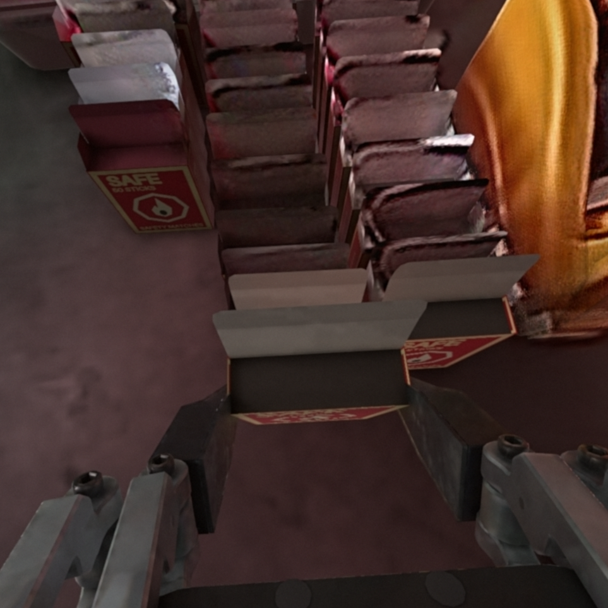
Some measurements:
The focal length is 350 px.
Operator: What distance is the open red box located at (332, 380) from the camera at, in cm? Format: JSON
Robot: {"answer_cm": 11.3}
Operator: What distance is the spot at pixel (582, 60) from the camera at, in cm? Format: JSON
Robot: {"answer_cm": 17.9}
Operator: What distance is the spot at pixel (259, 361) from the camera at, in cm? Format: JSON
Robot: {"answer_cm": 11.5}
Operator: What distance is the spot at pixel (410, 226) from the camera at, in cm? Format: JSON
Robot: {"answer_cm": 19.6}
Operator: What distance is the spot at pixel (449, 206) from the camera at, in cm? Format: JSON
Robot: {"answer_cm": 18.9}
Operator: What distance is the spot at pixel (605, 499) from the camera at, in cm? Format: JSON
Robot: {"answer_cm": 5.9}
